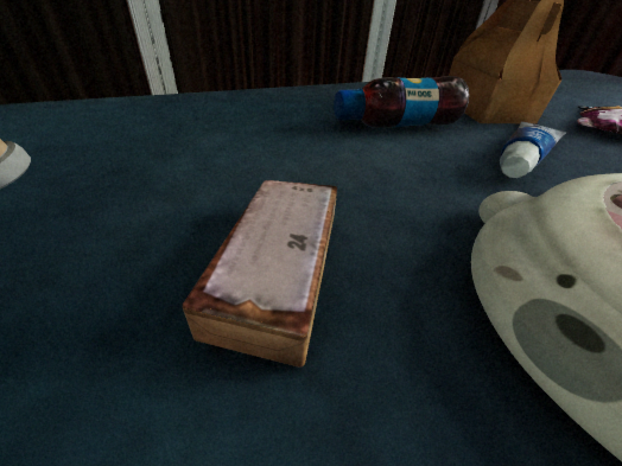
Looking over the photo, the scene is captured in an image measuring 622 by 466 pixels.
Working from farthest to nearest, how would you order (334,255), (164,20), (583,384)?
(164,20)
(334,255)
(583,384)

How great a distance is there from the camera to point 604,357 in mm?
116

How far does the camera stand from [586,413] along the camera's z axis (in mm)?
114

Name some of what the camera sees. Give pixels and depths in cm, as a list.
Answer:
- cardboard gable box (492, 66): 38.4 cm
- drink bottle (410, 106): 34.5 cm

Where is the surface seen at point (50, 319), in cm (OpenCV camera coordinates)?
(-13.2, 4.4, 14.6)

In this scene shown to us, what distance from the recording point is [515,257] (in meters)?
0.157

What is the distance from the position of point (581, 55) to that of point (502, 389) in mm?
1278

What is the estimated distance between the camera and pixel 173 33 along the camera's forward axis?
1.718ft

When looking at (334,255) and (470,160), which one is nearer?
(334,255)

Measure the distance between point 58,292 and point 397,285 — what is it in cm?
19.0

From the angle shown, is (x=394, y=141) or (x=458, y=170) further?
(x=394, y=141)

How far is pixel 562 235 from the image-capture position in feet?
0.517

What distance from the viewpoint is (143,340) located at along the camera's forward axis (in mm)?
141

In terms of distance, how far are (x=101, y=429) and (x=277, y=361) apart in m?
0.071

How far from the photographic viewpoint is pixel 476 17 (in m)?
1.098

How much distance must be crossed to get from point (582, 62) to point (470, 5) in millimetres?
395

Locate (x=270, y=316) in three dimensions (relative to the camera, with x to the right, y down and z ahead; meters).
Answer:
(-0.017, 0.035, 0.125)

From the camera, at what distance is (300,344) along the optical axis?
0.123 meters
